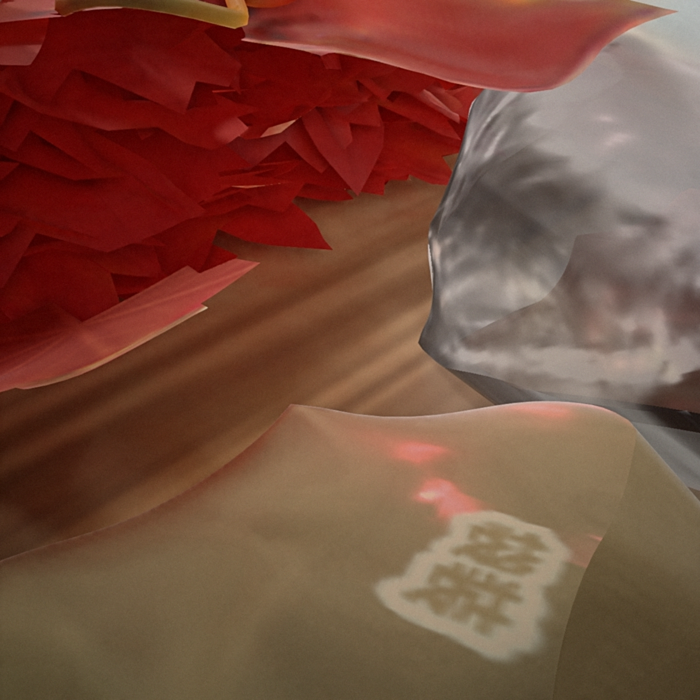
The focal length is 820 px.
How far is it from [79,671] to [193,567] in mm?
24

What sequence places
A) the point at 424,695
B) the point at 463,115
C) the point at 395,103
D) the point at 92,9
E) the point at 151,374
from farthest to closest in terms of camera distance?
1. the point at 463,115
2. the point at 395,103
3. the point at 151,374
4. the point at 92,9
5. the point at 424,695

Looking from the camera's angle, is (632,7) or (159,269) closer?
(632,7)

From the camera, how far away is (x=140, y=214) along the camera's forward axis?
0.233 meters

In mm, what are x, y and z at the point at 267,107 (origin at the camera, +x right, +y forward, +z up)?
(-28, 277, 82)

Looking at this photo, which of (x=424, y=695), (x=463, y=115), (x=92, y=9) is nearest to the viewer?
(x=424, y=695)

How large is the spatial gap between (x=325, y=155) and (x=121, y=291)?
100 millimetres

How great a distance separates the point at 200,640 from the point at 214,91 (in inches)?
8.01

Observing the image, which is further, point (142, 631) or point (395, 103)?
point (395, 103)

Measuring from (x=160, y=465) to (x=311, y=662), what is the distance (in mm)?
113

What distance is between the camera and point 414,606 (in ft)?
0.435

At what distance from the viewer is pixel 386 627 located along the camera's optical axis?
0.423 ft

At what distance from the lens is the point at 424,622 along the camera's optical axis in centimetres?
13.0

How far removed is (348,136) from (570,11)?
0.125 m

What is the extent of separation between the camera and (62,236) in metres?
0.222

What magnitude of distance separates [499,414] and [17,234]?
0.444 feet

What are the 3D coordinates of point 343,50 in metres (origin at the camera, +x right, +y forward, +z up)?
(-0.002, 0.202, 0.074)

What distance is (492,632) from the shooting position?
128mm

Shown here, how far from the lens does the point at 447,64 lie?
20.6 cm

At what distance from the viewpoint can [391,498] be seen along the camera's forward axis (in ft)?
0.506

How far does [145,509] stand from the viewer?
0.701 ft

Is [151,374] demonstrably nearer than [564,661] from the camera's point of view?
No

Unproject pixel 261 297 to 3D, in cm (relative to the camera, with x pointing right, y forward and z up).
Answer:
(-3.2, 29.2, 1.9)
